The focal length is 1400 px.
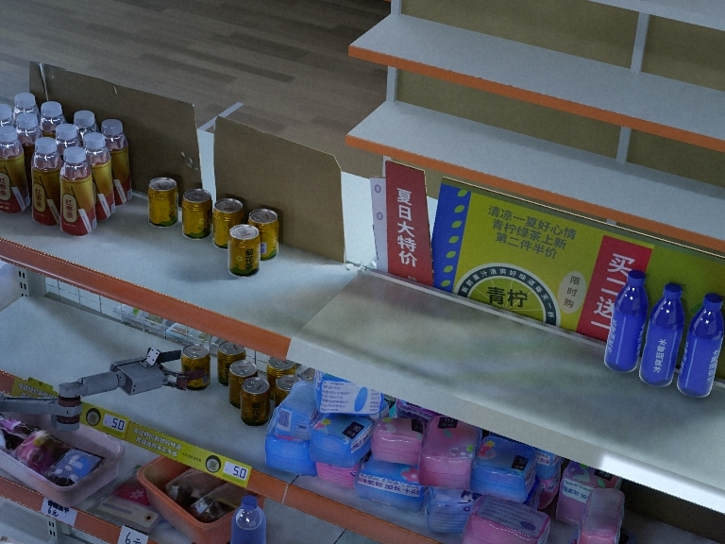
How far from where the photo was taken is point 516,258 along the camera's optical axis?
2.658 metres

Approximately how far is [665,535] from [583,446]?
1.555 feet

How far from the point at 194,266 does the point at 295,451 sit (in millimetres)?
428

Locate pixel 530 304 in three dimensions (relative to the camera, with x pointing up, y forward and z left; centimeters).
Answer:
(-6.3, 271.6, -32.6)

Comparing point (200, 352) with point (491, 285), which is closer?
point (491, 285)

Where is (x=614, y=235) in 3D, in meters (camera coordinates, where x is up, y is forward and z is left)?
(0.065, 2.509, -0.452)

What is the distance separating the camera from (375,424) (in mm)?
2790

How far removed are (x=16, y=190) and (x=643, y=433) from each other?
1.395 meters

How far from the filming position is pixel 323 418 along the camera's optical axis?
2789 mm

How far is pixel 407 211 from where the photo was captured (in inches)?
105.63

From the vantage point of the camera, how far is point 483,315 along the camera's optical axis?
2738mm

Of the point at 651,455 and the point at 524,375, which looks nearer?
the point at 651,455

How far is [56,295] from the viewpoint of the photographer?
3385 millimetres

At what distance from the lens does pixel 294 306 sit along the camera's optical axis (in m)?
2.730

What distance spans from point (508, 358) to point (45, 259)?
0.962m

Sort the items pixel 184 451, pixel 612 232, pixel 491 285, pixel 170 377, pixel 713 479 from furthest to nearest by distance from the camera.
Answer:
pixel 170 377 > pixel 184 451 > pixel 491 285 > pixel 612 232 > pixel 713 479

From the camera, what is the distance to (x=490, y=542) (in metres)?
2.643

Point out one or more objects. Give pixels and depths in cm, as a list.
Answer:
- blue bottle (629, 329): 254.1 cm
- gold can (238, 240): 276.5 cm
- soft wrapped pack (333, 447): 275.2 cm
